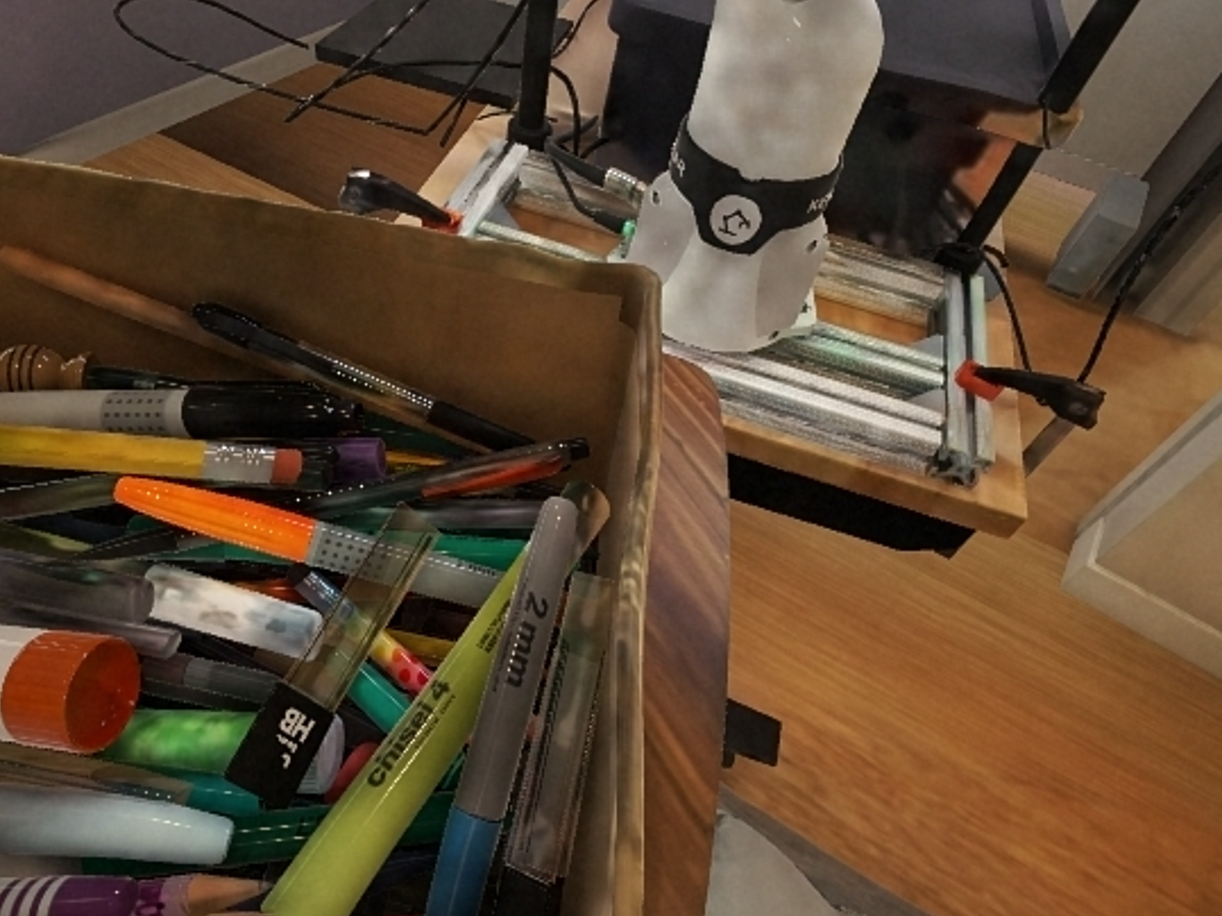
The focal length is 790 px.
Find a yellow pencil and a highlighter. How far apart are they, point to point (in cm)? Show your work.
Yellow pencil: pixel (134, 452), depth ≈ 15.4 cm
Highlighter: pixel (375, 801), depth ≈ 17.2 cm
Offset in the image plane ≈ 8.6 cm
Depth offset = 17.2 − 15.4 = 1.8 cm
Straight-line distance = √(offset in the image plane² + depth offset²) = √(8.6² + 1.8²) = 8.8 cm
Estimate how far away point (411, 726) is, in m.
0.182
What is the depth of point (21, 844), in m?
0.165
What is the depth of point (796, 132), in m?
0.506
